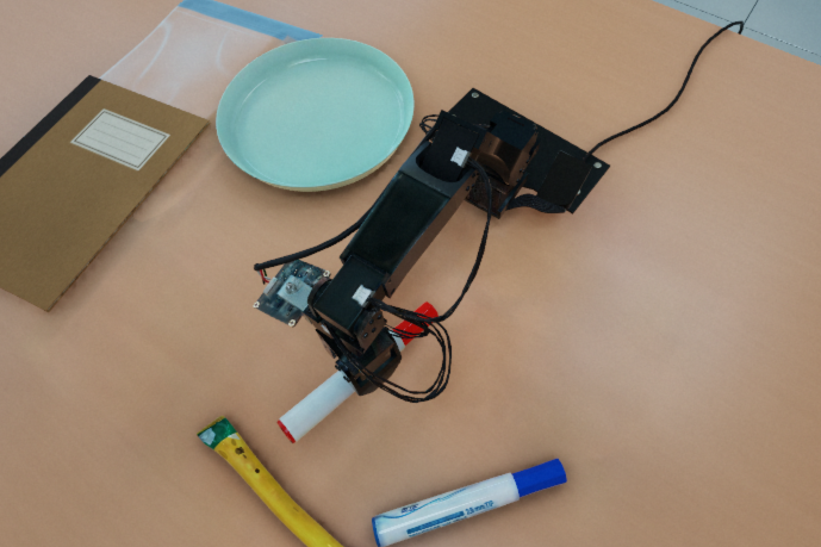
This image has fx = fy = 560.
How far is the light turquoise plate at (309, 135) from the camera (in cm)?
52.3
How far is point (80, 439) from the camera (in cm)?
38.9
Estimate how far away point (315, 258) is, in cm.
46.1
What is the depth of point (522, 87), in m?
0.558
